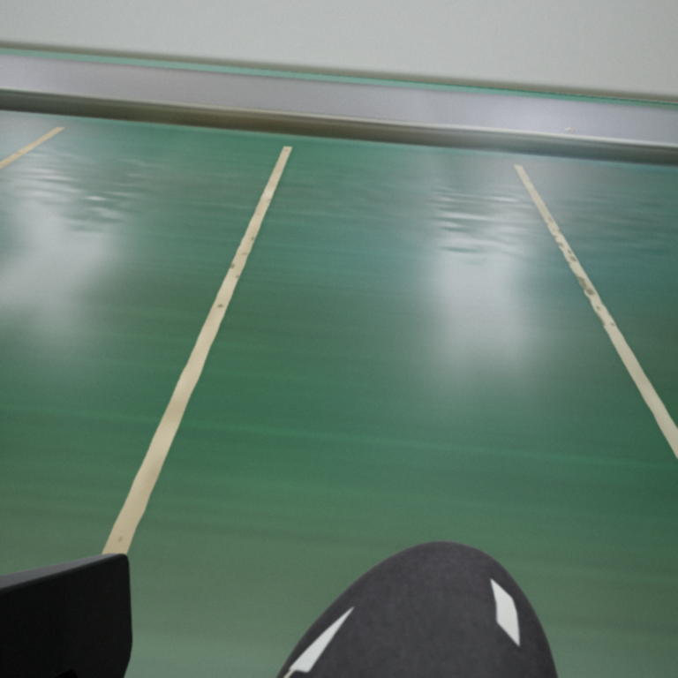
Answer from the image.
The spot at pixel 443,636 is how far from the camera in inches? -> 6.2 inches
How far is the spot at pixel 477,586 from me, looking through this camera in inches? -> 6.7 inches
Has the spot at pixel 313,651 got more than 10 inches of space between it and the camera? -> no
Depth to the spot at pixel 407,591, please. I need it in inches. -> 6.6 inches
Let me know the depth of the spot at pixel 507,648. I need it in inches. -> 6.2 inches
